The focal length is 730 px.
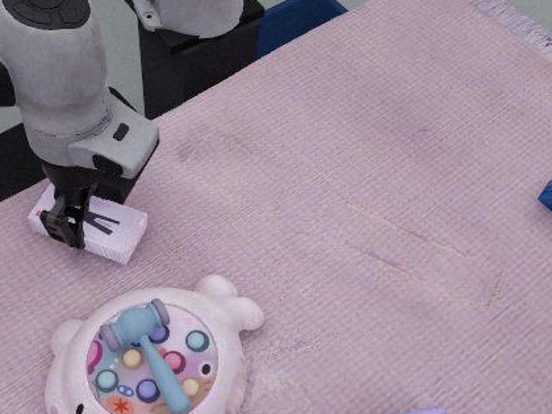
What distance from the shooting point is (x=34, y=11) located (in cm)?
60.2

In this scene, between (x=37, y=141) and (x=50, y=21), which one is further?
(x=37, y=141)

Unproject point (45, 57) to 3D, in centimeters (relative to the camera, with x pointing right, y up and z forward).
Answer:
(-19.4, 12.5, 61.7)

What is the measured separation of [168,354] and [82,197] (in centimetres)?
19.7

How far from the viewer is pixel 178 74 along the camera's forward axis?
1154 millimetres

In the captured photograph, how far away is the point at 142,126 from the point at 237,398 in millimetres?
299

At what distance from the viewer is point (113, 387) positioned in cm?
74.9

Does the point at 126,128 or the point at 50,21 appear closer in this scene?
the point at 50,21

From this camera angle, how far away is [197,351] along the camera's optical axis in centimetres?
78.1

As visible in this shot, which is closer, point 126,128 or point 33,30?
point 33,30

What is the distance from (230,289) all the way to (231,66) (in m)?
0.481

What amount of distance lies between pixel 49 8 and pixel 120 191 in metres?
0.191

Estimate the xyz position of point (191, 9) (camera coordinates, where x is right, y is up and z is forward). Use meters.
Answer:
(-0.124, 0.287, 1.081)

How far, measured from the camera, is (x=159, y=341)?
783 mm

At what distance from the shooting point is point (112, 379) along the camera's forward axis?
2.455ft

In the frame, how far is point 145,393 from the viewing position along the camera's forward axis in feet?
2.438

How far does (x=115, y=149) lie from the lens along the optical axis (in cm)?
71.5

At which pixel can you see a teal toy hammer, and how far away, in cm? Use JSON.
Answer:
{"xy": [136, 318], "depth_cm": 75.5}
